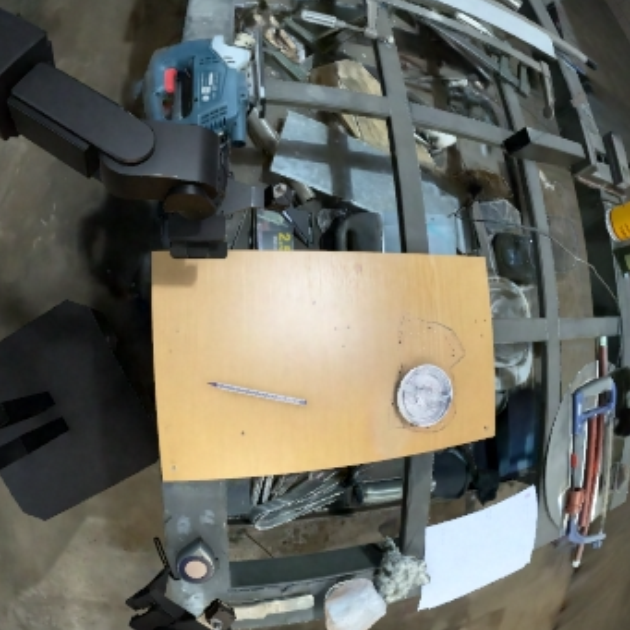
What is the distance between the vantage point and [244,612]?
0.519m

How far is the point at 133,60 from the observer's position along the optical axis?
4.807ft

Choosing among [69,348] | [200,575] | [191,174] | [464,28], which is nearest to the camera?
[191,174]

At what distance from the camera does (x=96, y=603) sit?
1196mm

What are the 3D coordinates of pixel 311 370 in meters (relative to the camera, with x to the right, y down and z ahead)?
(-0.005, 0.082, 0.588)

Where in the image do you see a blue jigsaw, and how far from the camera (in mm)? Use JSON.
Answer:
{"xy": [209, 72], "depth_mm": 540}

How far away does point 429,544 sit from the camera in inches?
25.35

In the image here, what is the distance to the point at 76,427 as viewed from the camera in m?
1.073

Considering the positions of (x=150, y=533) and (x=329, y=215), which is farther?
(x=150, y=533)

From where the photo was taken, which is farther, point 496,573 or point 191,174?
point 496,573

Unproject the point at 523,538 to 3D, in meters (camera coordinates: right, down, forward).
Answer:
(0.481, 0.495, 0.713)

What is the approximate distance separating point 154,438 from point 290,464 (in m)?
0.767

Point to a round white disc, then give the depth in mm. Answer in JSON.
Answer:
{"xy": [414, 388], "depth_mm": 618}

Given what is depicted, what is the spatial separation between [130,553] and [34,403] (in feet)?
2.644

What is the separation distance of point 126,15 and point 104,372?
1.794 meters

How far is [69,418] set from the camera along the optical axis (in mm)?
1068

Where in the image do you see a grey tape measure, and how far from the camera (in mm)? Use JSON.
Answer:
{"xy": [193, 562], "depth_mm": 493}

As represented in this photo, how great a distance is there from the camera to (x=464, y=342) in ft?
2.221

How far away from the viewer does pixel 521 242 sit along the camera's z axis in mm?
1077

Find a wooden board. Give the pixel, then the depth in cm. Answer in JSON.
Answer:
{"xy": [270, 331], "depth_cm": 57.6}

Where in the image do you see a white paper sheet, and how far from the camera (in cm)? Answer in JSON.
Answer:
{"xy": [460, 547], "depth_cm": 66.3}

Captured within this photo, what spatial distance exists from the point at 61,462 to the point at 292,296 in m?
1.036
